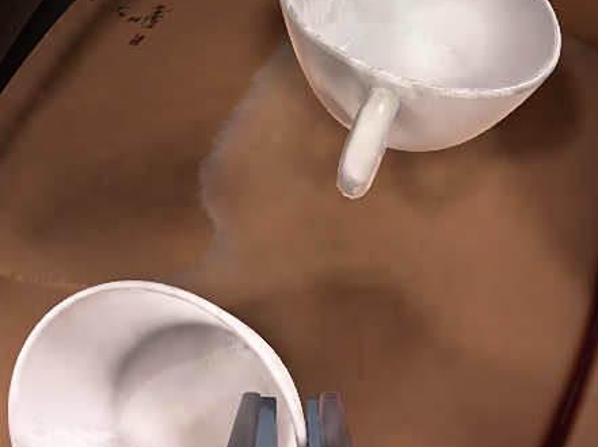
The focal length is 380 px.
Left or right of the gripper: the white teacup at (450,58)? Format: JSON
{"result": "right"}

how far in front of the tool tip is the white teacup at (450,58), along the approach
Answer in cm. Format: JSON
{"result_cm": 9.1}

